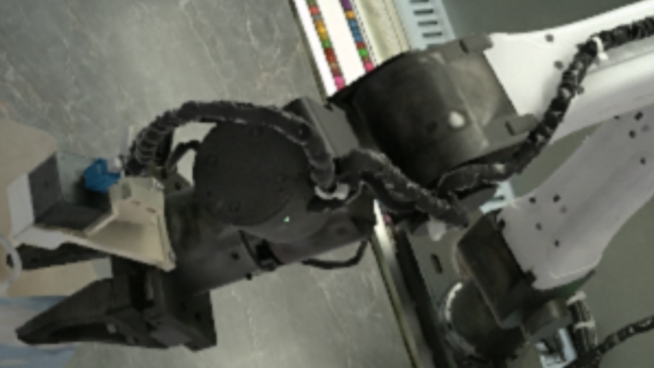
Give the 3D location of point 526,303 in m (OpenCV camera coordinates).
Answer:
(0.137, 0.082, 1.433)

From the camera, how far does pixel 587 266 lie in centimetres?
142.7

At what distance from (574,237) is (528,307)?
0.287 ft

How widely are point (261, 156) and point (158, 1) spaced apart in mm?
630

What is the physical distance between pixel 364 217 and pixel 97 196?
0.144m

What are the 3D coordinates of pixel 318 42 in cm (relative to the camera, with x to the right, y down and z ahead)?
(-0.7, -11.2, 167.9)

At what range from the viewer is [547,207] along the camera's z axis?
1389 millimetres

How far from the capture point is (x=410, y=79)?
42.82 inches

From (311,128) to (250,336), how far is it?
56.2cm

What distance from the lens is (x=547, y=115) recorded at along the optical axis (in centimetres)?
109.0

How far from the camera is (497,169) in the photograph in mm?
1076

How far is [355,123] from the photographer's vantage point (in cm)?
110.8

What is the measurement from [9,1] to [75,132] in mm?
118

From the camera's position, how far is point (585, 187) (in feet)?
4.447

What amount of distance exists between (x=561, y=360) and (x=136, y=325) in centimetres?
57.2

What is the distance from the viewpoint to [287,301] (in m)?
1.549

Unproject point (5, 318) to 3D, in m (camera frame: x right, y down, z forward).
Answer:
(-0.182, 0.076, 1.189)

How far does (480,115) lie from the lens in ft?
3.568
